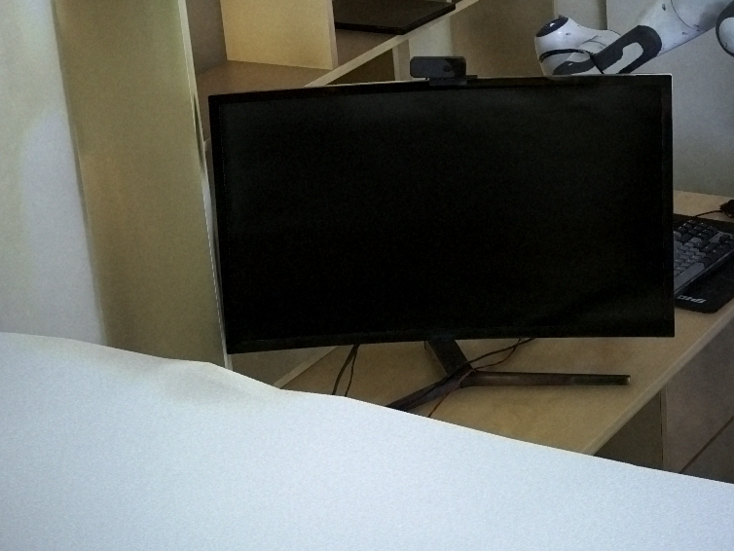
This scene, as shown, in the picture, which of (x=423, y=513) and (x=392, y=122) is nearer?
(x=423, y=513)

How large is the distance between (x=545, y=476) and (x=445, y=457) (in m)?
0.132

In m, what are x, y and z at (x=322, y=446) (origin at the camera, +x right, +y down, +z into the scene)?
(-0.049, 0.190, 2.404)

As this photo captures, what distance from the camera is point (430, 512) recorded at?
2.275 m

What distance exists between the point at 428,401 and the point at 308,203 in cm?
40.8

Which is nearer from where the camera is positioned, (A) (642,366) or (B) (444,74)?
(B) (444,74)

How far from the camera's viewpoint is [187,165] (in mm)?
3438

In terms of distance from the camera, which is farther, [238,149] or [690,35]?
[690,35]

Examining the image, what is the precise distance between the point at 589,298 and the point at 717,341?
0.828 m

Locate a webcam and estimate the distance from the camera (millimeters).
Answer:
(437, 70), 3389 millimeters

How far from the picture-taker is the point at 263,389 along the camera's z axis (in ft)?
8.379

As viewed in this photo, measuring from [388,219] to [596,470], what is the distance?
48.04 inches

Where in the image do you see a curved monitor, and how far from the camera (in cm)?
(554, 252), 346.1 cm

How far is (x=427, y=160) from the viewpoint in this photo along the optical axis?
11.279 feet

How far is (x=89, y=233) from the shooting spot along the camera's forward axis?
364.5cm

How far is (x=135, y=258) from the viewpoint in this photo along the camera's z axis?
11.731 ft

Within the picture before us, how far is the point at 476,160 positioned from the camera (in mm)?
3434

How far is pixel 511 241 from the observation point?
3465 mm

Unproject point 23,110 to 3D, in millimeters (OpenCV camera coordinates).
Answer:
(-549, -264, 3463)
